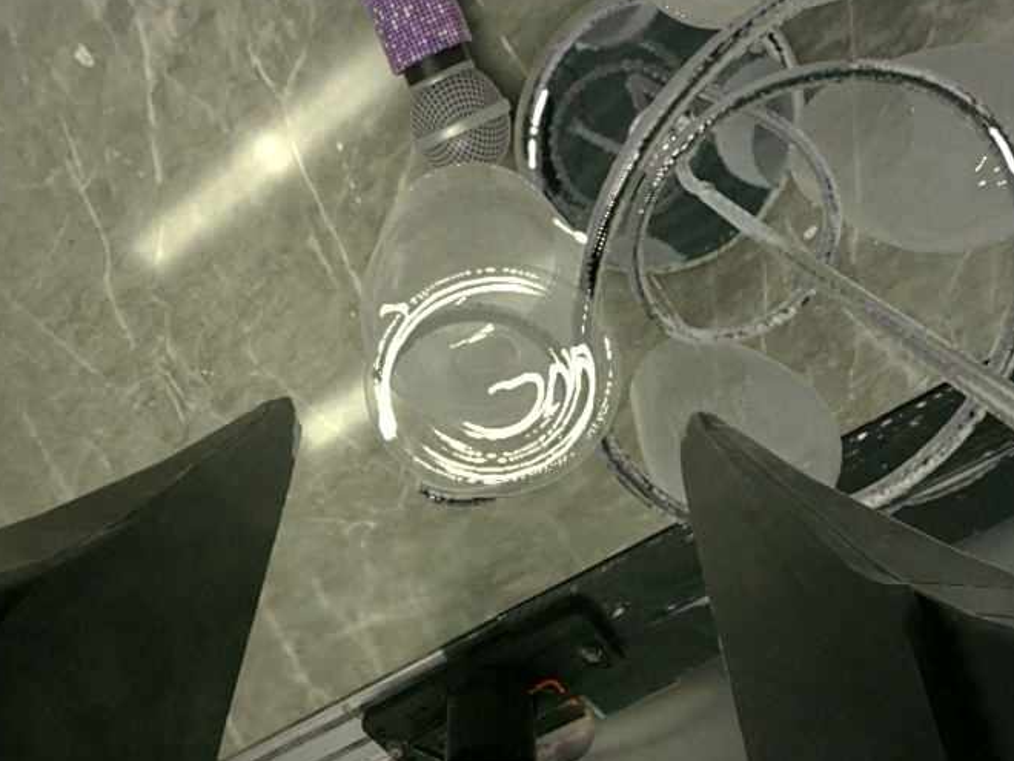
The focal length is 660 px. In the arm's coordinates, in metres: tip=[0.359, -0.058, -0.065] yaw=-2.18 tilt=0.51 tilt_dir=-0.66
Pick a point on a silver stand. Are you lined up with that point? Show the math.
Silver stand: at (679, 185)
Where the gripper would land: (484, 380)
Offset right in the image ≈ 0.101 m
Offset up in the image ≈ 0.004 m
Image right, in the arm's axes = (cos(yaw), sin(yaw)) = (cos(-2.18), sin(-2.18)) = (-0.572, -0.820)
Image up, in the arm's axes = (-sin(yaw), cos(yaw)) = (0.820, -0.572)
Move = offset right · image right + offset up · image up = 0.101 · (-0.572, -0.820) + 0.004 · (0.820, -0.572) = (-0.054, -0.085) m
Target = tip + move = (0.359, -0.058) + (-0.054, -0.085) = (0.305, -0.143) m
Length of the move = √((-0.054)² + (-0.085)²) = 0.101 m
Lined up (within 0.02 m)? 0.101 ≥ 0.02, so no
